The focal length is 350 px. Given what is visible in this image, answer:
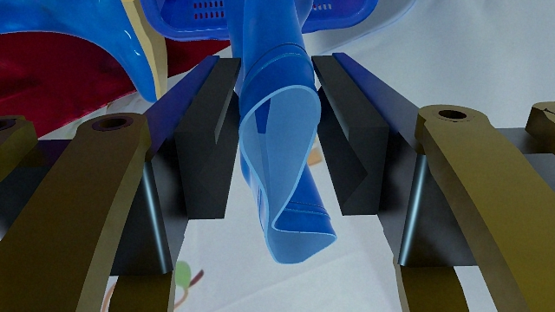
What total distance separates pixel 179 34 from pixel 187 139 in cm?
38.7

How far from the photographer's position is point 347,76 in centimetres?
9.8

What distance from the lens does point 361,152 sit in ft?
0.22

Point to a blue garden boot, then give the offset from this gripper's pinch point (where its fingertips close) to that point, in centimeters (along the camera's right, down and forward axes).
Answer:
(270,87), offset (-0.2, 0.6, -2.9)

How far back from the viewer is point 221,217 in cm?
7.4

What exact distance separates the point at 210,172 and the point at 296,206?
12.4 centimetres

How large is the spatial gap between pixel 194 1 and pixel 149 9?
6.5 cm

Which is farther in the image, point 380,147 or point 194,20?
point 194,20

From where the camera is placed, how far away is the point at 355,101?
0.08m

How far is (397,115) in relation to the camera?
6.7 centimetres

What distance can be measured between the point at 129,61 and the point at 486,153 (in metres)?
0.50

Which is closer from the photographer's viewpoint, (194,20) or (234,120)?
(234,120)

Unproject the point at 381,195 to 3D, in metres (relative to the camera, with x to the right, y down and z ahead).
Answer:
(0.021, 0.008, 0.071)

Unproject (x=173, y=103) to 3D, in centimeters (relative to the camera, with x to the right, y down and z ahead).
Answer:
(-2.3, -1.1, 7.7)

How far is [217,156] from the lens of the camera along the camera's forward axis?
0.275 feet

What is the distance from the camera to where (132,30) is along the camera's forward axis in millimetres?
446

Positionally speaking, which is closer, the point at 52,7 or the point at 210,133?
the point at 210,133

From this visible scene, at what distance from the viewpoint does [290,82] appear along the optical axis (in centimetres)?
9.7
